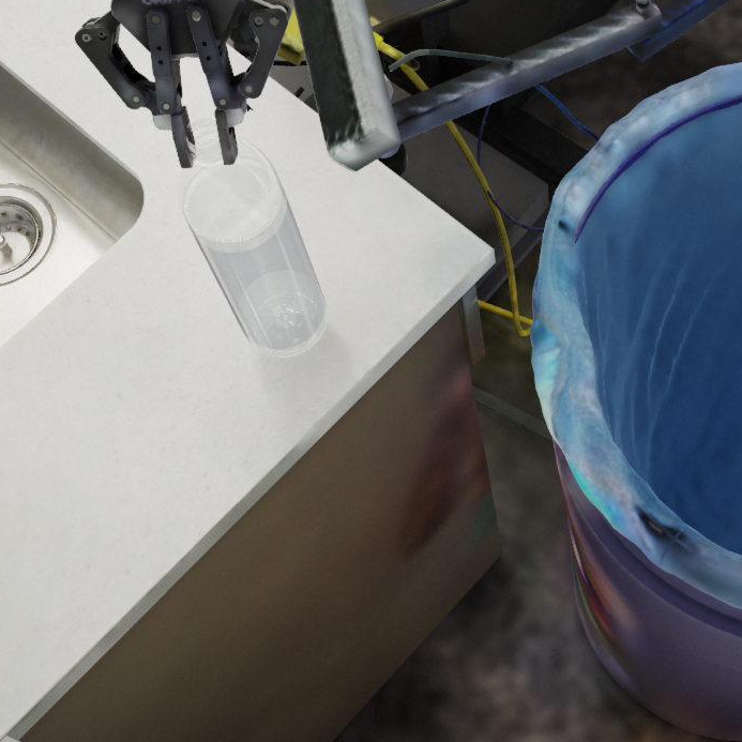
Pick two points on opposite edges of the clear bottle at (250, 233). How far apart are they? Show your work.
Physical size ≈ 6.9 cm
Edge pixels: (204, 255), (293, 215)
Size in pixels = sqrt((293 - 204)^2 + (255 - 215)^2) = 98 px
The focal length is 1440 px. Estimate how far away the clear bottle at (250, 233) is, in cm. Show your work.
Distance from the camera = focal length * physical size / size in pixels = 1440 * 6.9 / 98 = 101.4 cm
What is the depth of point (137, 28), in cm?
89.4
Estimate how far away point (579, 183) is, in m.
1.302
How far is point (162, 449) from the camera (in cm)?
117.7
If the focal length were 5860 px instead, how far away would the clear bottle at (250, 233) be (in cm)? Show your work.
Distance from the camera = focal length * physical size / size in pixels = 5860 * 6.9 / 98 = 412.6 cm
